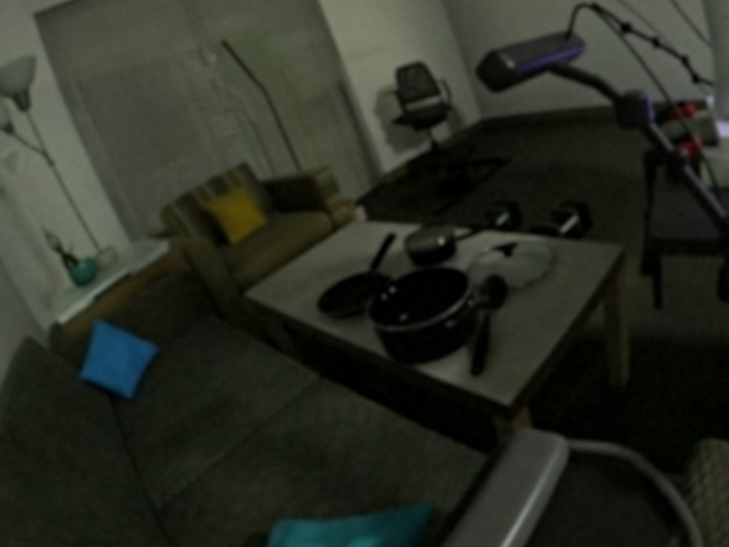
Query: Camera distance of the black serving spoon located at (492, 290)?
Result: About 38.3 inches
Query: In this picture, how far from the camera is the blue cushion located at (115, 354)?
Result: About 50.6 inches
Query: camera to the big pot located at (426, 309) distance pls
Result: About 40.5 inches
Query: How far does the camera sit from the small black saucepan located at (431, 260)?
Result: About 46.7 inches
